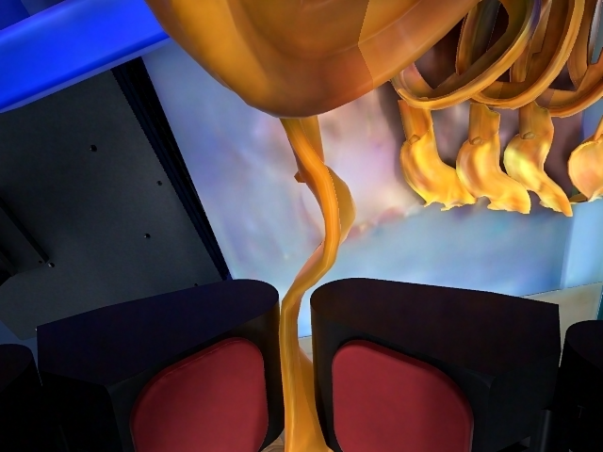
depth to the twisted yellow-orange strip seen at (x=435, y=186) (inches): 11.1
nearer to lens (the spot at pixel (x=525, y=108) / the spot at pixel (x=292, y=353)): spot at pixel (x=292, y=353)
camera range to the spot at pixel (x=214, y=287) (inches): 4.0
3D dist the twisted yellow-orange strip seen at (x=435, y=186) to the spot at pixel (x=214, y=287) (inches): 8.9
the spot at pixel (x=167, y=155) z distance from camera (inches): 27.0
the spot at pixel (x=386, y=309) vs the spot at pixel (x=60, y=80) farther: spot at pixel (x=60, y=80)
